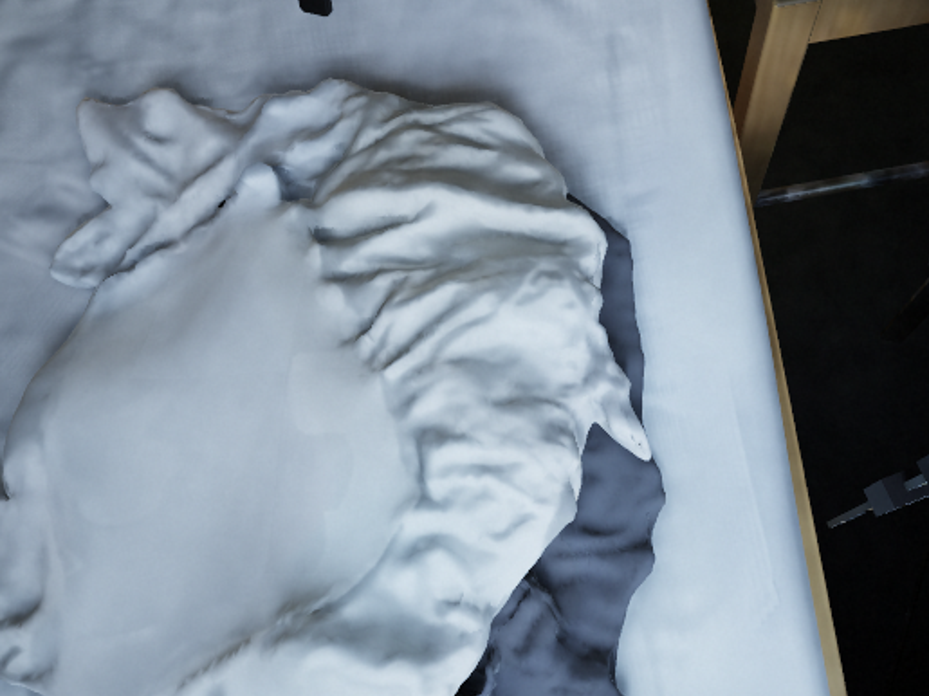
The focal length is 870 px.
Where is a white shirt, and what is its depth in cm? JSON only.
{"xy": [338, 496], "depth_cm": 50.5}
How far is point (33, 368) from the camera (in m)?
0.609
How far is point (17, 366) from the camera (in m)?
0.610
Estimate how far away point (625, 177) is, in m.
0.640
